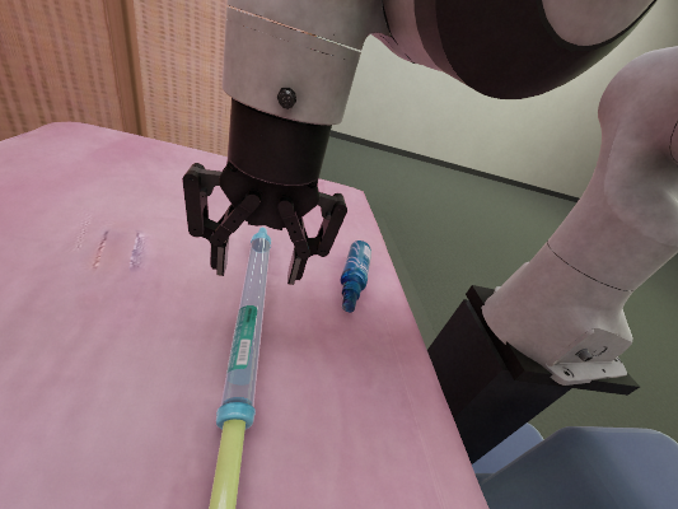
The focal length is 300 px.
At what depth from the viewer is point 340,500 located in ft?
0.81

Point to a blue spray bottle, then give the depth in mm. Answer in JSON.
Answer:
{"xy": [358, 269], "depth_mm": 449}

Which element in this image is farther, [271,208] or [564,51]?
[271,208]

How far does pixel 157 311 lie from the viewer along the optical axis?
0.34 metres

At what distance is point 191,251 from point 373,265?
11.59 inches

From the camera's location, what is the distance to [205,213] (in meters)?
0.28

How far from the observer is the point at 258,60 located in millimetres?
173

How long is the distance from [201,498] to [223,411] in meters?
0.06

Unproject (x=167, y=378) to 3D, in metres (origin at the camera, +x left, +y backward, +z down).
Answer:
(0.164, -0.286, 0.118)

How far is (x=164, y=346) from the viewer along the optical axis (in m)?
0.31

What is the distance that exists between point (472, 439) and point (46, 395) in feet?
2.03

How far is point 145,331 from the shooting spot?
0.32m

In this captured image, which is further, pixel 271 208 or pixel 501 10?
pixel 271 208

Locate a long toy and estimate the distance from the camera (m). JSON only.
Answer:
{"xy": [242, 414], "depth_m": 0.251}

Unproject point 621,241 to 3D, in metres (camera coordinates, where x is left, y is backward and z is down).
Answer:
(-0.315, -0.340, -0.015)

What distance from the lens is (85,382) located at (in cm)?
26.3

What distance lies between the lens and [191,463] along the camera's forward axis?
9.43 inches

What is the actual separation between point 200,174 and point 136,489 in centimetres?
23.9

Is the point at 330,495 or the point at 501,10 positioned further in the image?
the point at 330,495
